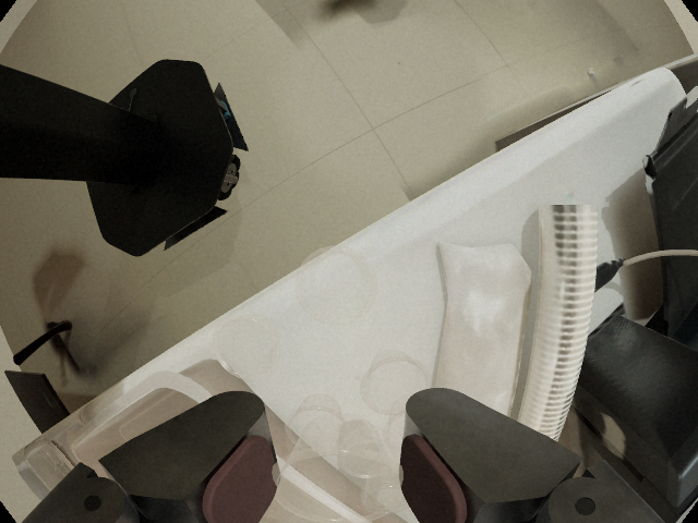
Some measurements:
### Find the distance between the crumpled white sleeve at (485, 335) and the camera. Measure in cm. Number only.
17.8

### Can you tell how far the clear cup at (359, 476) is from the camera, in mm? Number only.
94

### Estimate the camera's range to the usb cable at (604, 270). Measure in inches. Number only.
6.5

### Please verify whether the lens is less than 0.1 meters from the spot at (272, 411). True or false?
false

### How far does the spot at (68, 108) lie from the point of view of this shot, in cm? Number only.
29.9

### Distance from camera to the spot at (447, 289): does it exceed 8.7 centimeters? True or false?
true

